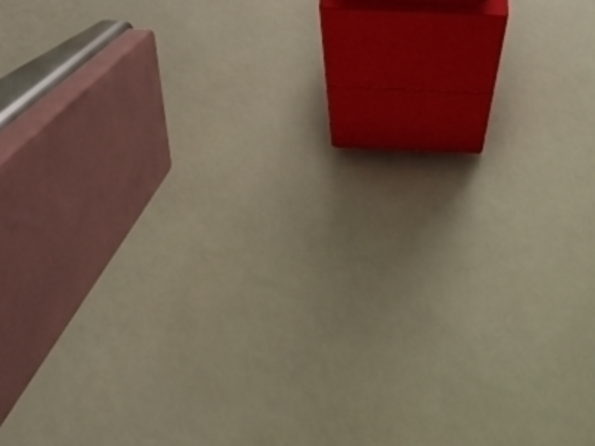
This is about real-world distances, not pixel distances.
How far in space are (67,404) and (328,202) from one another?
6.2 cm

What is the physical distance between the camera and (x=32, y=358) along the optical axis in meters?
0.072

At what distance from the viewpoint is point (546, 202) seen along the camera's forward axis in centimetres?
15.6

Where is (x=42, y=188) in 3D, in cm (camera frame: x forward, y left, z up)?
(7.4, 2.2, 0.3)

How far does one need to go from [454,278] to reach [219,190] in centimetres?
5.2

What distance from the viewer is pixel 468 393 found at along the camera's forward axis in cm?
13.8

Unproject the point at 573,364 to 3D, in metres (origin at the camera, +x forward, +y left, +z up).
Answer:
(0.138, -0.051, -0.026)

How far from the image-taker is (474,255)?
151mm

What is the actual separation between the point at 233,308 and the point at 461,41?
65 mm

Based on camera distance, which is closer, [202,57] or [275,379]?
[275,379]

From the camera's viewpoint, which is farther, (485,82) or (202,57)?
(202,57)

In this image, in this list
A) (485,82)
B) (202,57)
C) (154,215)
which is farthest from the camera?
(202,57)

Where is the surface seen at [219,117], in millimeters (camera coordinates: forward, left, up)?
(175, 16, 23)

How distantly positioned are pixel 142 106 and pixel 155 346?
62mm

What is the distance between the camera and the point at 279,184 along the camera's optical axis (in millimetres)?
164

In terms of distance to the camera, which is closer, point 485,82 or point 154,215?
point 485,82

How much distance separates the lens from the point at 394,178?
0.162 m

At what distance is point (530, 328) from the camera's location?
143 mm

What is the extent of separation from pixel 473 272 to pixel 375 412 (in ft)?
0.111

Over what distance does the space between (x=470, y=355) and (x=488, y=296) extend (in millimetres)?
13

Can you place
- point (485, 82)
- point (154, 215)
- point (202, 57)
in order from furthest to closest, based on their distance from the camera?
1. point (202, 57)
2. point (154, 215)
3. point (485, 82)

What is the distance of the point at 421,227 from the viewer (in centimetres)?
15.6

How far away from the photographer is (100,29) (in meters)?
0.100
